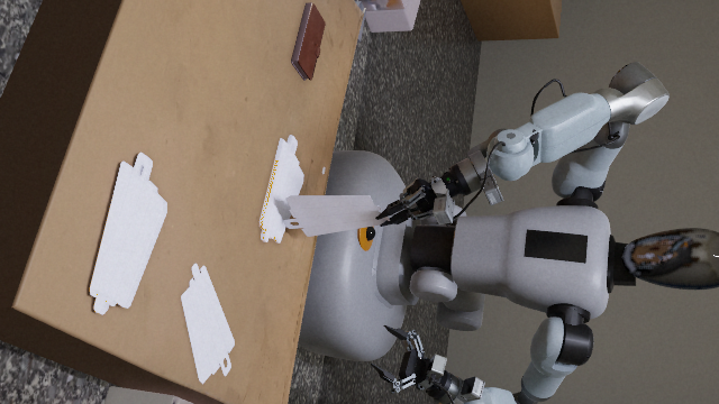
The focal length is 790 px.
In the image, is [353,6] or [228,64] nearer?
[228,64]

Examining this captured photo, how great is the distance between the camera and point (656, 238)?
5.893 feet

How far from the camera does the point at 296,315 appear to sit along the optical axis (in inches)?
72.28

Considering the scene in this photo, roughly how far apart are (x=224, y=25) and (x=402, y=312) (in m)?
1.133

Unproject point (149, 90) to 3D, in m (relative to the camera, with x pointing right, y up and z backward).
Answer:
(-0.347, 0.185, -1.302)

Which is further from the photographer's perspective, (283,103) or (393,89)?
(393,89)

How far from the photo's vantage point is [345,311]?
1981 millimetres

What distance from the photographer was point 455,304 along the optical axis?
7.403 ft

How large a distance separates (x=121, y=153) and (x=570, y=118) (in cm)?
88.7

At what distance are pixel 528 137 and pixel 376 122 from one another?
4.168 ft

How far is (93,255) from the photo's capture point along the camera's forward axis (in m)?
1.188

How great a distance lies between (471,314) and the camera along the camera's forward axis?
2.318 meters

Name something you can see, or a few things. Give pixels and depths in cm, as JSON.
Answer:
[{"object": "brown phone case", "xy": [305, 64], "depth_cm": 181.1}, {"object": "carton blank", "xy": [198, 308], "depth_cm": 146.5}]

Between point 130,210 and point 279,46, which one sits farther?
point 279,46

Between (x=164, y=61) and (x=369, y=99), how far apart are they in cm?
144.2

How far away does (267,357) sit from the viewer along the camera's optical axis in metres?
1.728

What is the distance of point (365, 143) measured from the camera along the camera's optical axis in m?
2.721

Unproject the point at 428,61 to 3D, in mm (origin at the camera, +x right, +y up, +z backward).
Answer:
(294, 601, -3349)
